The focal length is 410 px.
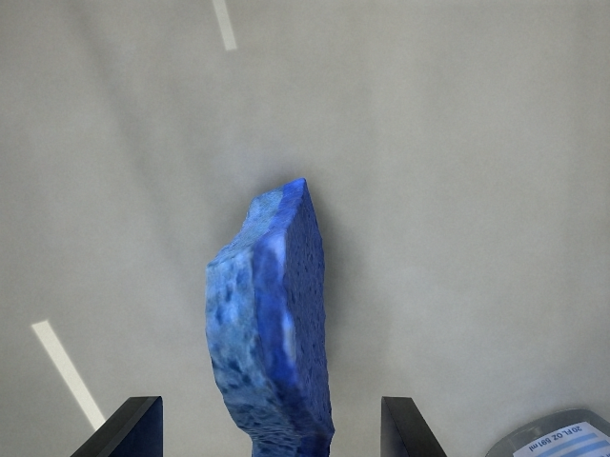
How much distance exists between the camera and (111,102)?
0.419 feet

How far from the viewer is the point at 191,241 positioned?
0.490 ft

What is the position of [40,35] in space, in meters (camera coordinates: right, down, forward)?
(-0.076, -0.056, 0.118)

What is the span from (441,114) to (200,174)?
9.1cm

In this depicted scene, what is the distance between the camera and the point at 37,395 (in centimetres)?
15.9

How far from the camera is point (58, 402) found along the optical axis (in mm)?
162

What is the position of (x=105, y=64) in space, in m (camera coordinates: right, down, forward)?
(-0.060, -0.050, 0.124)

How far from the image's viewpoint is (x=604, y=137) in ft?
0.56

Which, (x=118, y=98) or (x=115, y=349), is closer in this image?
(x=118, y=98)

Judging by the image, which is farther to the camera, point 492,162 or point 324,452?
point 492,162

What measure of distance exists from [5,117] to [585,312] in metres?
0.26

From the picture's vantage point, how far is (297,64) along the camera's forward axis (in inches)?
5.31

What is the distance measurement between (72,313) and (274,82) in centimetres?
11.1

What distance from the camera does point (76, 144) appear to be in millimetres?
130

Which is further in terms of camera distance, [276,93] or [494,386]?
[494,386]

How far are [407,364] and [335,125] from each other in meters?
0.12

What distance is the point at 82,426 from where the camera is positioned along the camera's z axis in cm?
16.9
